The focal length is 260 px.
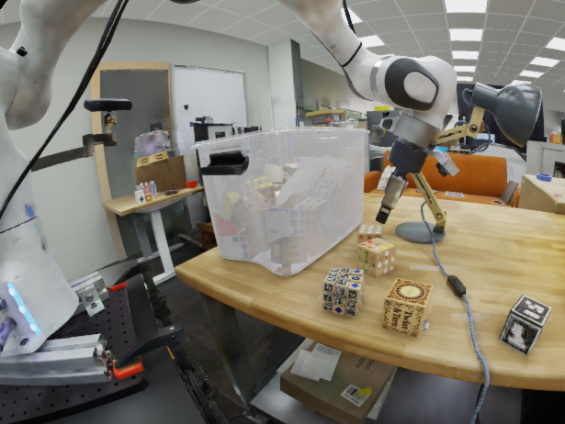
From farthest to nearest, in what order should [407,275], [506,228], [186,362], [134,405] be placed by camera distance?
[506,228], [407,275], [186,362], [134,405]

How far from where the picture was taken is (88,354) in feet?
0.663

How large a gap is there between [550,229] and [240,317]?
1.629 meters

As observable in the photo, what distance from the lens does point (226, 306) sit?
2.288ft

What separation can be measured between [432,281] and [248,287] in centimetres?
35.8

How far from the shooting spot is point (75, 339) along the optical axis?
0.740 ft

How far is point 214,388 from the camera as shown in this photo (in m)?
0.979

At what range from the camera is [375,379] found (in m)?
0.659

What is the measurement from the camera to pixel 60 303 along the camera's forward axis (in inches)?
9.85

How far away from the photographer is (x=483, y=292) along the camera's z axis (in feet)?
1.152

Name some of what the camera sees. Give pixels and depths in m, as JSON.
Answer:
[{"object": "desk lamp", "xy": [523, 106], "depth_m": 0.327}, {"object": "puzzle box", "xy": [401, 309], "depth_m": 0.302}, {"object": "wooden cube", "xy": [375, 263], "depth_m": 0.460}, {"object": "lamp cord switch", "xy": [457, 287], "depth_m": 0.360}]

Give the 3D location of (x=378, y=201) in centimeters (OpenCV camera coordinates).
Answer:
(39.5, -4.6, 101.8)

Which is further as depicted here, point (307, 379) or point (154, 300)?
point (307, 379)

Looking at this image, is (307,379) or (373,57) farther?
(307,379)

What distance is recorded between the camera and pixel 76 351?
0.203 metres

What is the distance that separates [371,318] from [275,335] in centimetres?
110.9

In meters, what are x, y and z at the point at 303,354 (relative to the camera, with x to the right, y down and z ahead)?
(0.066, 0.502, 0.818)

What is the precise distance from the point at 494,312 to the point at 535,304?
0.284 feet
